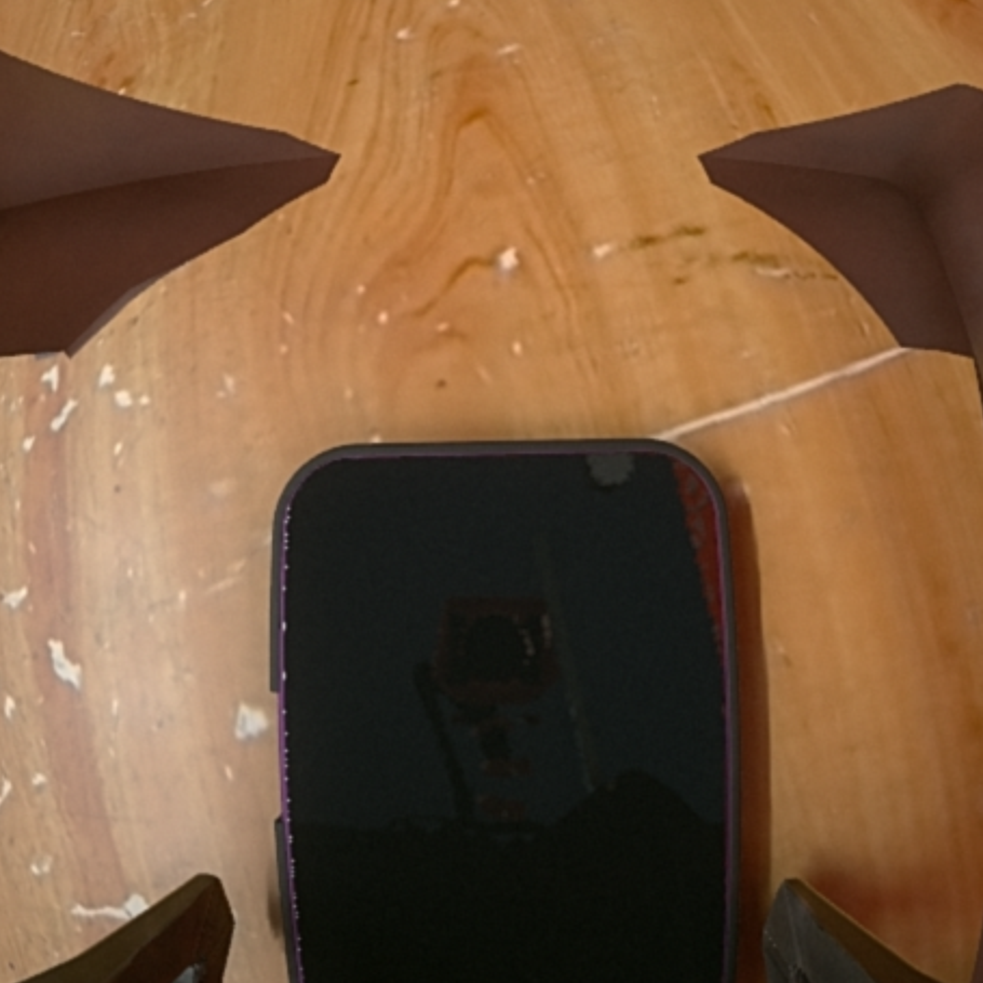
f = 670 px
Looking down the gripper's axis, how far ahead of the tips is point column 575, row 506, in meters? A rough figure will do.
approximately 0.03 m

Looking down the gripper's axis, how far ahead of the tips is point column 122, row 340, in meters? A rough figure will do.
approximately 0.06 m

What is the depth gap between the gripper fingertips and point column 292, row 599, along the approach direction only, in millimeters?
approximately 24 mm

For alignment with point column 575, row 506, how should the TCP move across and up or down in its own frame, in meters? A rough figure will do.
right: 0.01 m, then up: 0.06 m

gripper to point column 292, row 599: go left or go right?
left

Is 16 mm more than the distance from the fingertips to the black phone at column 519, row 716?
nope

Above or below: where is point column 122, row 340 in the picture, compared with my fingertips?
above

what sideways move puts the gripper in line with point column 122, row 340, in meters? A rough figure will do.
left: 0.08 m

